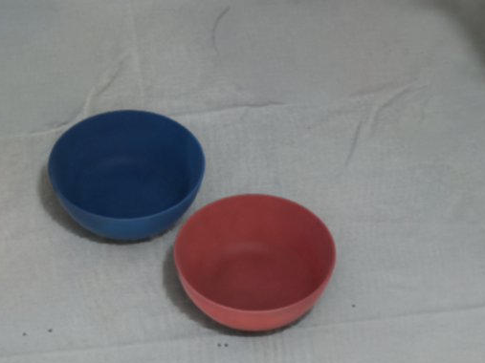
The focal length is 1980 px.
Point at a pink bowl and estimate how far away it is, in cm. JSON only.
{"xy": [284, 252], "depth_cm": 159.1}
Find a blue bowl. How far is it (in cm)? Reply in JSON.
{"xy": [164, 165], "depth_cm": 165.6}
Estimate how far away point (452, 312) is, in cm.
155.5
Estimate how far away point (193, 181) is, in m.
1.625
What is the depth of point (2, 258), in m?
1.599
